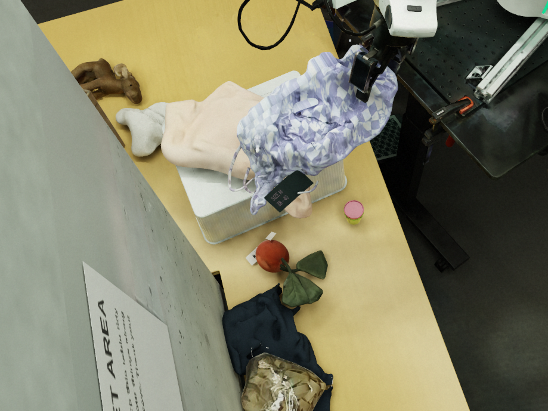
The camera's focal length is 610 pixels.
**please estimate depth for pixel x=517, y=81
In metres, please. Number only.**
1.38

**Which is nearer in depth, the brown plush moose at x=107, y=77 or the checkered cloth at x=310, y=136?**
checkered cloth

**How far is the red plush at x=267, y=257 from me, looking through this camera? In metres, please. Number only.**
1.39

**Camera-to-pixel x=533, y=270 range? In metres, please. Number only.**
2.13

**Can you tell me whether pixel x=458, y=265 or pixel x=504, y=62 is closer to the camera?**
pixel x=504, y=62

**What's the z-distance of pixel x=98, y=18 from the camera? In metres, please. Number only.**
1.81

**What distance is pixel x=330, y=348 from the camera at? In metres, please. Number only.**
1.37

